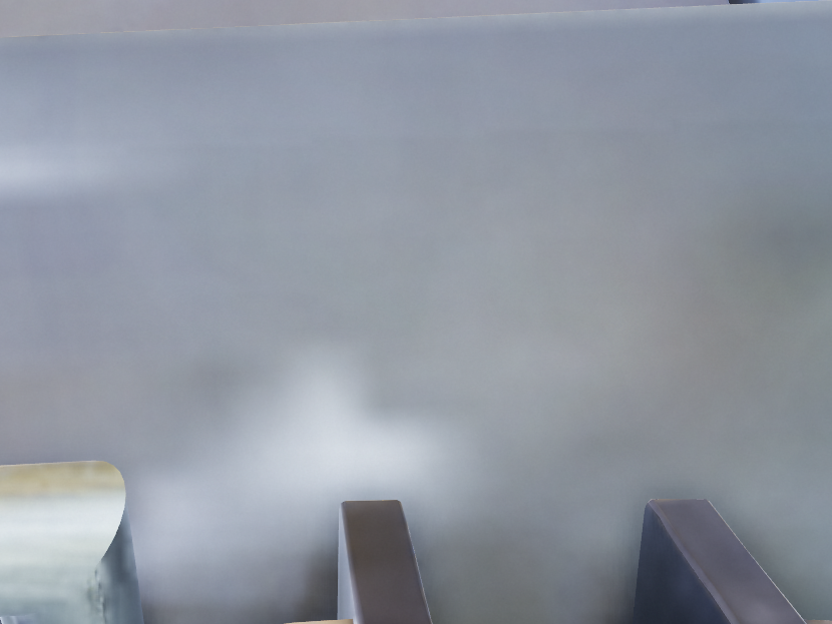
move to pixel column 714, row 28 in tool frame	0.05 m right, 0.06 m up, 0.09 m forward
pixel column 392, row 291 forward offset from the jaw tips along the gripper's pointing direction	0.05 m
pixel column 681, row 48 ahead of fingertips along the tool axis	0.09 m
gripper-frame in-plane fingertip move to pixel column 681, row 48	0.04 m right, 0.05 m up
